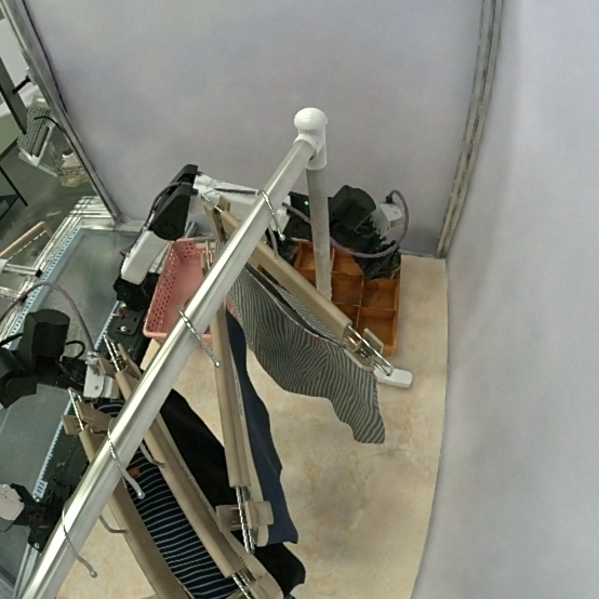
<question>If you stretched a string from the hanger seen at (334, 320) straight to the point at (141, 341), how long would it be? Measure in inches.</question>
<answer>27.9</answer>
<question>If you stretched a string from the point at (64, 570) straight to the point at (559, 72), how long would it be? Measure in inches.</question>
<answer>23.9</answer>
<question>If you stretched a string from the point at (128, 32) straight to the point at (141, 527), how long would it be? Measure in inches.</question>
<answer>33.9</answer>
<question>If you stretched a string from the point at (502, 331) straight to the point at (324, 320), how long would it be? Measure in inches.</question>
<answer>12.6</answer>
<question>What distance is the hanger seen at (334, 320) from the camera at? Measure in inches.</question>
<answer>11.6</answer>
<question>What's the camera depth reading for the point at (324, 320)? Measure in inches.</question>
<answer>12.2</answer>
